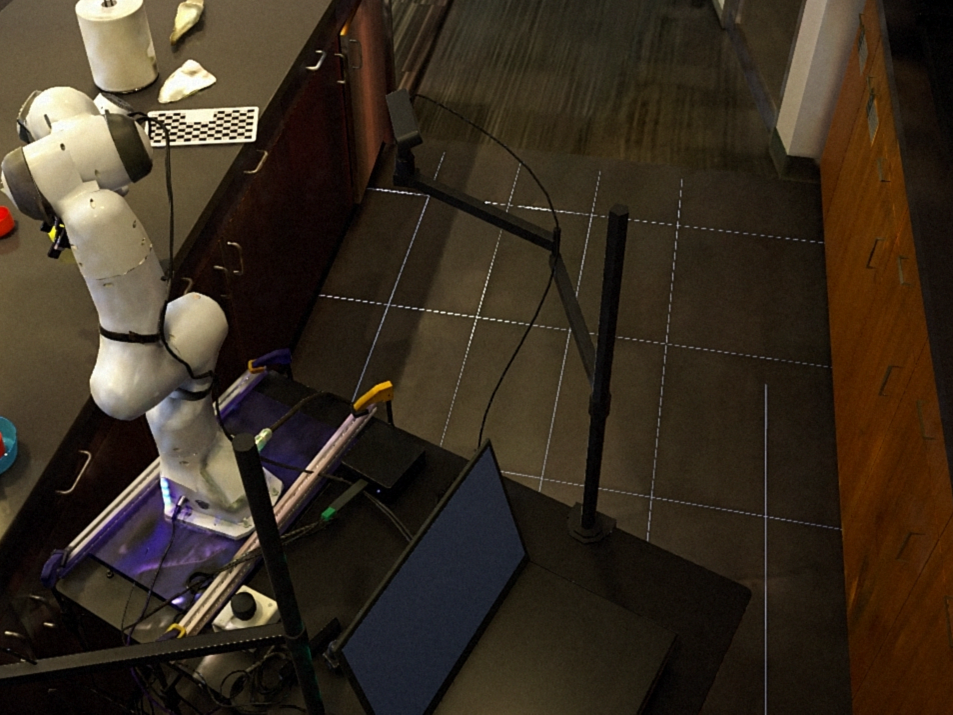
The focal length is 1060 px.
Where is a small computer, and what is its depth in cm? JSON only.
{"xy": [399, 454], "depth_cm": 191.7}
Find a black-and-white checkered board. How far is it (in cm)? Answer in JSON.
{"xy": [245, 128], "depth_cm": 262.8}
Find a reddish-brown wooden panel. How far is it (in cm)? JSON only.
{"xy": [360, 61], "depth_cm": 341.2}
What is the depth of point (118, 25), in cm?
265.5
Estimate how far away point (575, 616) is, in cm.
163.5
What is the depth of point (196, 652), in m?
1.37
